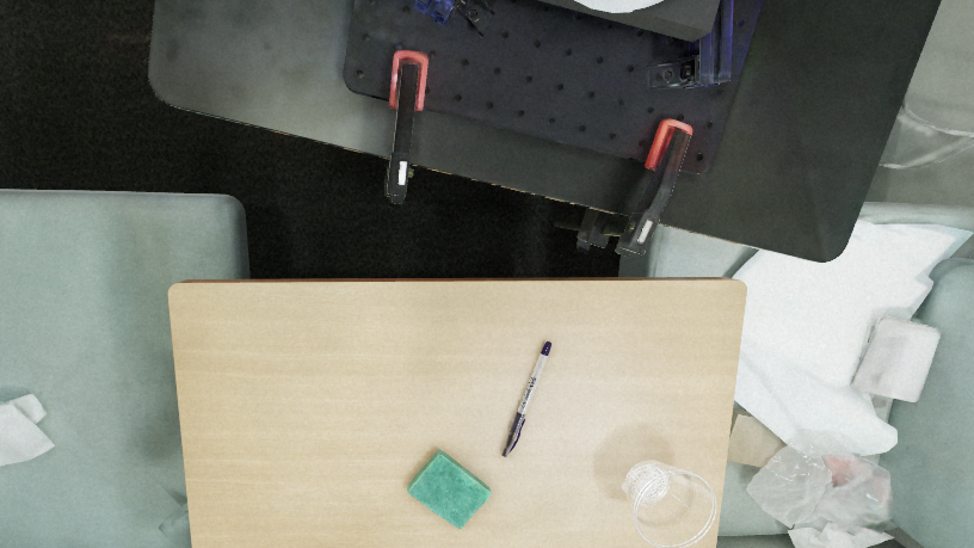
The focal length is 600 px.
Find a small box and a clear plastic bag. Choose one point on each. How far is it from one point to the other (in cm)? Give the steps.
Small box: at (904, 373), depth ≈ 98.0 cm
Clear plastic bag: at (801, 482), depth ≈ 101.7 cm
Offset in the image plane ≈ 23.5 cm
Depth offset = 101.7 - 98.0 = 3.7 cm
Straight-line distance = √(offset in the image plane² + depth offset²) = √(23.5² + 3.7²) = 23.8 cm
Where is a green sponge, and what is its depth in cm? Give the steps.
Position in the image: (457, 500)
Edges: (421, 468), (476, 511)
Size in pixels = √((476 - 421)² + (511 - 468)²) = 70 px
True size ≈ 8.3 cm
Depth = focal length · true size / size in pixels = 600 · 8.3 / 70 = 71.1 cm
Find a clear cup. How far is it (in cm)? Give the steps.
Position in the image: (684, 500)
Edges: (645, 541), (706, 480)
Size in pixels = √((706 - 645)² + (541 - 480)²) = 86 px
True size ≈ 9.5 cm
Depth = focal length · true size / size in pixels = 600 · 9.5 / 86 = 66.3 cm
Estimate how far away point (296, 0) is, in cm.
45.1
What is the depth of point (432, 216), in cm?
137.4
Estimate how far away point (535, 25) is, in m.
0.458
